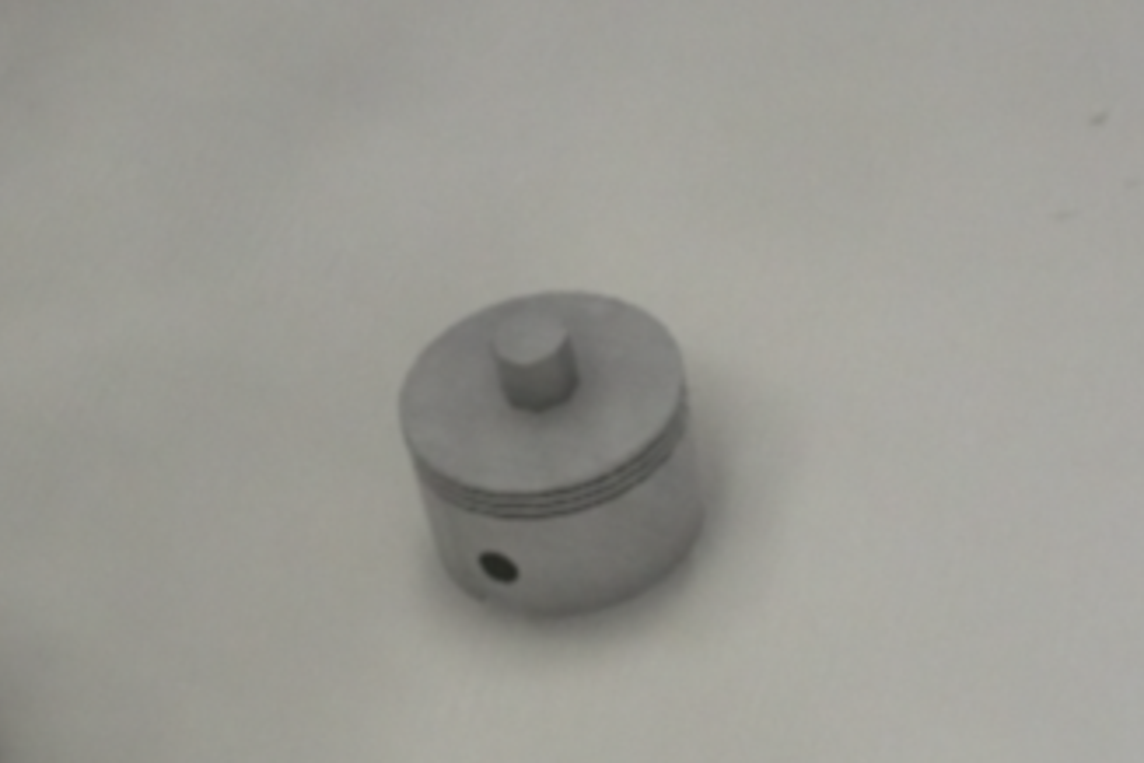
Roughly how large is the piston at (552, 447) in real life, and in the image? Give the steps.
Physical span ≈ 10.0 cm
Opposite edges: (522, 298), (585, 612)
Span in pixels = √((585 − 522)² + (612 − 298)²) = 320 px
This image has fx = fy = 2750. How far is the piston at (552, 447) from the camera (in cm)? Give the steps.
Distance = focal length × physical span / span in pixels = 2750 × 10.0 / 320 = 85.9 cm
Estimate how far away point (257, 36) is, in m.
1.068
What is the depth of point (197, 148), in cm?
101.9
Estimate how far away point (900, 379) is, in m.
0.878
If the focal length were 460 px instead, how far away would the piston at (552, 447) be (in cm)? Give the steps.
Distance = focal length × physical span / span in pixels = 460 × 10.0 / 320 = 14.4 cm
